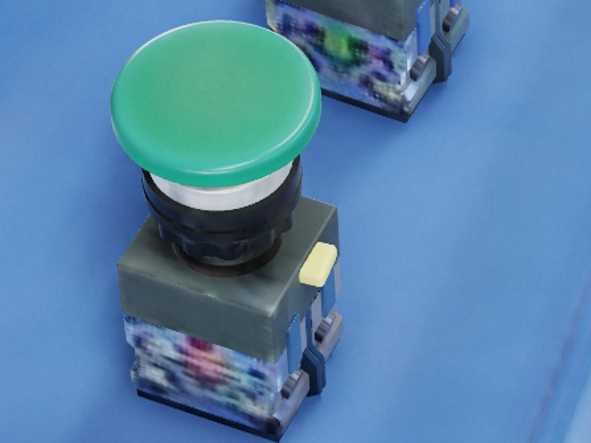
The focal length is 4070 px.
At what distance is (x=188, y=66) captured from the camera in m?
0.729

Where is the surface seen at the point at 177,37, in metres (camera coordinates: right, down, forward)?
(-0.021, -0.033, 0.736)

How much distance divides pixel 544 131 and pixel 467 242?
0.110 feet

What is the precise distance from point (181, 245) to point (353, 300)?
6.2 centimetres

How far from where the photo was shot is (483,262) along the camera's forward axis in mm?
799

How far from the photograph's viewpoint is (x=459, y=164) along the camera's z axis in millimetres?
817

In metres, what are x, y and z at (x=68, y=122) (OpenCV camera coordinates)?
(-0.046, -0.020, 0.829)

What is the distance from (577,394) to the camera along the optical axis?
2.440ft

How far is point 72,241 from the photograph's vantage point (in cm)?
80.8

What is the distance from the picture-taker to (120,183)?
0.818 metres

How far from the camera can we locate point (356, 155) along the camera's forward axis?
0.820 meters

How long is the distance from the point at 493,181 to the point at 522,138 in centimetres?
1.3

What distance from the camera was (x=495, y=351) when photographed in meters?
0.784

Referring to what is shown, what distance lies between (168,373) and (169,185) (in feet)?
0.175
